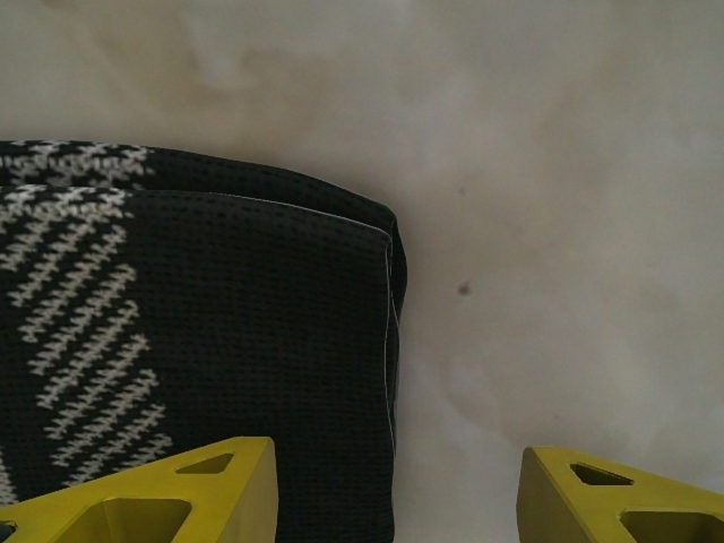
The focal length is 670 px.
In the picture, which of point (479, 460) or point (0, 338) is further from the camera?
point (479, 460)

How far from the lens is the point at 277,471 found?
107 millimetres

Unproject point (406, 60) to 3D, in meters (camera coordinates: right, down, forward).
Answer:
(0.006, -0.028, 0.088)

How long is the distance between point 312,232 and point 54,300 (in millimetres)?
39

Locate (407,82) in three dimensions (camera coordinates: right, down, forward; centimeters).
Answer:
(0.6, -2.5, 8.9)

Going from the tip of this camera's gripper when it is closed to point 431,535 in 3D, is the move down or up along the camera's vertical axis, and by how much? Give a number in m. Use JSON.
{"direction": "down", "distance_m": 0.021}

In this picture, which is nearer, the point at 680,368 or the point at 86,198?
the point at 86,198

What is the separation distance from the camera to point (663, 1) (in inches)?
3.35

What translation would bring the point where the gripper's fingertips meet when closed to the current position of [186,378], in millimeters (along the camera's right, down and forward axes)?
(-31, -13, 4)

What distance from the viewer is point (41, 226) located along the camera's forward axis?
3.48 inches

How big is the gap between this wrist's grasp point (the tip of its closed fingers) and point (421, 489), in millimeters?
29

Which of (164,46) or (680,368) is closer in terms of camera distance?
(164,46)

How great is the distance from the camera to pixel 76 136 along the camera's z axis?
9.1cm

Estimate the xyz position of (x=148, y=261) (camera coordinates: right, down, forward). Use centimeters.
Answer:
(-2.9, -0.1, 9.0)

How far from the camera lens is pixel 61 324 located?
9.5cm

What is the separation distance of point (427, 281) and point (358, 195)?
0.02m

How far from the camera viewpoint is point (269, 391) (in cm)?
9.9

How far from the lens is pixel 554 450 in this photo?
8.5 centimetres

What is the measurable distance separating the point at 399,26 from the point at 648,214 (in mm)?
45

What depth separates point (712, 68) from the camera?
0.292 feet

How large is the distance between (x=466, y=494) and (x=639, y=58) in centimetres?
7.9

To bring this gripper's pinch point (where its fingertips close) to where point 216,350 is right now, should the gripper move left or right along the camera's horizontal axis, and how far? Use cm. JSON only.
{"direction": "left", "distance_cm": 2.6}

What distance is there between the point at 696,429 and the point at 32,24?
0.12 meters

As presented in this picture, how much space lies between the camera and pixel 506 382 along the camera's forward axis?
4.37 inches

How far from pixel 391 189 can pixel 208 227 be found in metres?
0.03
